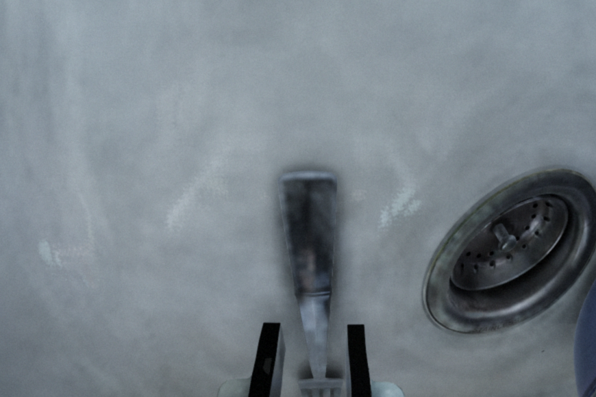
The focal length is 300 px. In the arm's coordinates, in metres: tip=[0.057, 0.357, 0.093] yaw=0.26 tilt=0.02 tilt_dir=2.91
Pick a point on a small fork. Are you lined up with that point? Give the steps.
Small fork: pixel (312, 202)
Spot straight below the gripper: (313, 323)
Gap right in the picture ≈ 0.001 m
Gap up in the picture ≈ 0.058 m
Picture right, in the arm's axes = (cos(yaw), sin(yaw)) = (cos(0.26), sin(0.26)) = (0.966, 0.257)
Picture up, in the arm's axes = (-sin(yaw), cos(yaw)) = (-0.257, 0.966)
Move = gap right × picture right + gap up × picture up = 0.001 × (0.966, 0.257) + 0.058 × (-0.257, 0.966) = (-0.014, 0.056) m
New position = tip + move = (0.057, 0.357) + (-0.014, 0.056) = (0.043, 0.413) m
Distance to move = √((-0.014)² + 0.056²) = 0.058 m
Lined up (within 0.02 m)? 0.058 ≥ 0.02, so no
